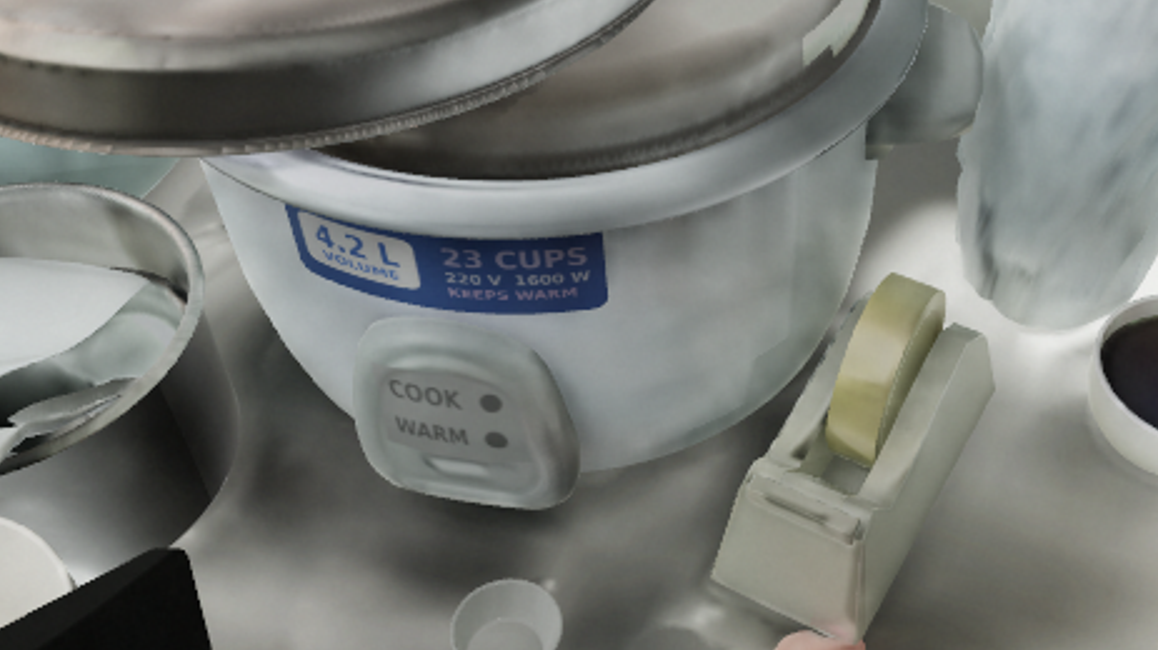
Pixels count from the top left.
Seen from the camera, the large white plastic bag near <1111, 96> lies at a depth of 62.4 cm.
Of the tape dispenser near <924, 401> and the white rice cooker near <586, 273>, the more remote from the camera is the tape dispenser.
